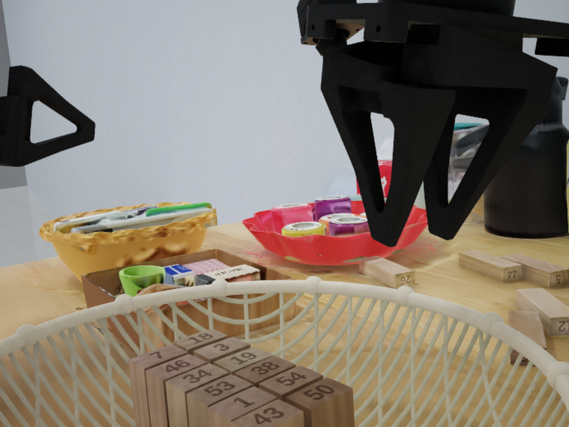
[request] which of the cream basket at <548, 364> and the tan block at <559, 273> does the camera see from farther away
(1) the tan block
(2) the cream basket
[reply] 1
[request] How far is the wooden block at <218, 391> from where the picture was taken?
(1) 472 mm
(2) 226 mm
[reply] 2
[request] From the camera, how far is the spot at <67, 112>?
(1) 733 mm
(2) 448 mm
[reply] 2
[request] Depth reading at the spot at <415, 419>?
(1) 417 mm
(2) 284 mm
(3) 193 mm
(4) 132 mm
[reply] 2
